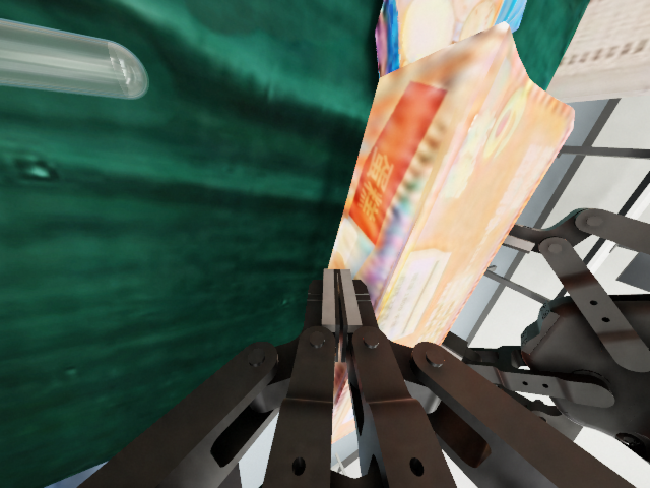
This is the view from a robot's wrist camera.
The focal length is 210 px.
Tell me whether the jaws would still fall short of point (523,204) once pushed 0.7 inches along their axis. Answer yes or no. yes
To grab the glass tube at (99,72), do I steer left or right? Left for the glass tube at (99,72).
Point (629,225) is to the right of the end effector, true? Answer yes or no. yes
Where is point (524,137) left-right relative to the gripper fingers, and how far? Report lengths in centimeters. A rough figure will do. Probably 8 centimeters right.
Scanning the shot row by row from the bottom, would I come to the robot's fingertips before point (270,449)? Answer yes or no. No.
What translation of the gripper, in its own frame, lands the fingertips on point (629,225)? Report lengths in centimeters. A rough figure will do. You'd move 14 centimeters right, 3 centimeters up and 1 centimeter forward.
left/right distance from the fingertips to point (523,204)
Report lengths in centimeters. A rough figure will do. Maybe 10 centimeters right.
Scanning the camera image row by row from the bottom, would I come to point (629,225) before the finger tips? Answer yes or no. No.
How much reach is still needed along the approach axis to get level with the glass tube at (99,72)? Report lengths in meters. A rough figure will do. Approx. 0.02 meters.
